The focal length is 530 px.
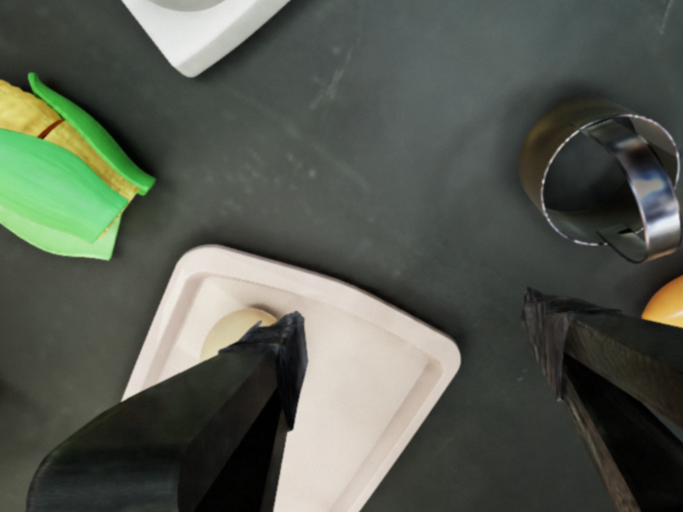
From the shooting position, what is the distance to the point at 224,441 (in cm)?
8.8

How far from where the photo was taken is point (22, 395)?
0.982 feet

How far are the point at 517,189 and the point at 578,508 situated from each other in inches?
9.61

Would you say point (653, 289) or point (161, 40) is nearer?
point (161, 40)

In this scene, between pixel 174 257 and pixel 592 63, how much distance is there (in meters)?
0.21

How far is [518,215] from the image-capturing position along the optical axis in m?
0.24

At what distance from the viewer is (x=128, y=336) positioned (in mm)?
281

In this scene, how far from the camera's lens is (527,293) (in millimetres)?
136

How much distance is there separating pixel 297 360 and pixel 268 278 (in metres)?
0.12

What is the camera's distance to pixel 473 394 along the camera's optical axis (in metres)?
0.30

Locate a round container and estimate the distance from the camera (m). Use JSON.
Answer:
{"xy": [612, 221], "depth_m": 0.225}

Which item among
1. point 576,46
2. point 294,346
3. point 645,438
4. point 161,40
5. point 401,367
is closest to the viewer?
point 645,438

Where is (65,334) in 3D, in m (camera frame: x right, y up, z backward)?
(-0.137, -0.039, -0.280)

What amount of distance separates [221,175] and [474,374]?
0.17 meters

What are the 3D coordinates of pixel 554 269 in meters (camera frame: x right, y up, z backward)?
(0.109, -0.007, -0.259)

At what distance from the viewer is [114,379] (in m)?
0.29

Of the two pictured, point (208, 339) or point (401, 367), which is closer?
point (208, 339)

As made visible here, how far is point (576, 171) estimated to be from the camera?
23.4 cm
